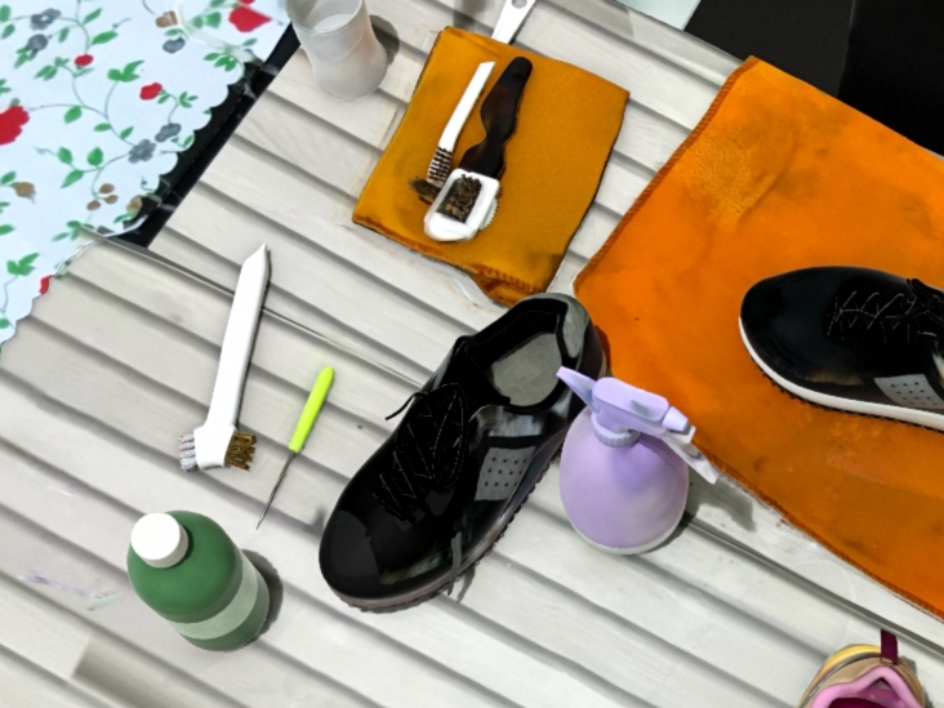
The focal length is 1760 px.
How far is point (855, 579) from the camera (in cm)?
116.3
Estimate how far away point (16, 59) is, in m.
1.291
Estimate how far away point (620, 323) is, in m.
1.219
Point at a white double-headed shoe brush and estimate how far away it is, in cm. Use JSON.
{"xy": [216, 452], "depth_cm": 118.1}
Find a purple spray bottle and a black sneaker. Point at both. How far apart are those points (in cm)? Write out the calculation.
Purple spray bottle: pixel (639, 498), depth ≈ 108.1 cm
Black sneaker: pixel (441, 504), depth ≈ 111.2 cm
Difference across the image ≈ 12.5 cm
Depth difference = 111.2 - 108.1 = 3.1 cm
Total distance = sqrt(difference across the image^2 + depth difference^2) = sqrt(12.5^2 + 3.1^2) = 12.9 cm
